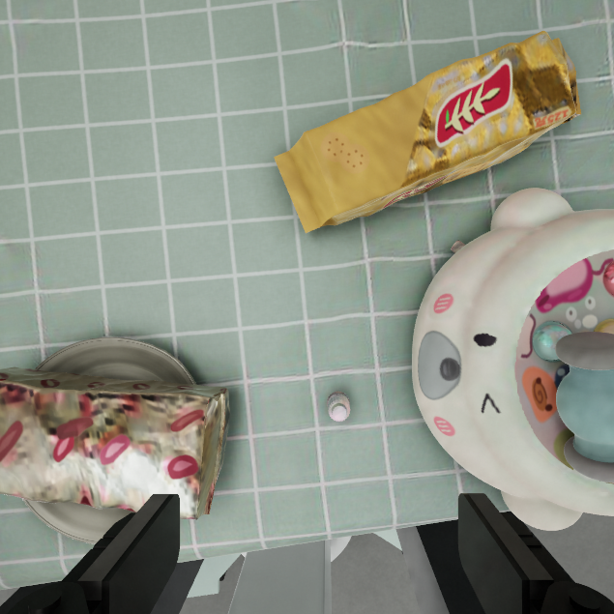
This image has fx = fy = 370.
hand-frame displacement to the yellow biscuit packet near <474, 103>:
0.092m right; 0.186m up; 0.107m forward
hand-frame displacement to the blue toy hammer near <607, 416>:
0.138m right; 0.011m up; 0.060m forward
hand-frame displacement to the point at <31, 90>:
0.210m left; 0.217m up; 0.148m forward
hand-frame displacement to the point at <40, 118>:
0.204m left; 0.197m up; 0.148m forward
hand-frame displacement to the point at <393, 30>:
0.050m right; 0.260m up; 0.147m forward
distance camera to the silvery beige packet near <71, 436>:
0.223m
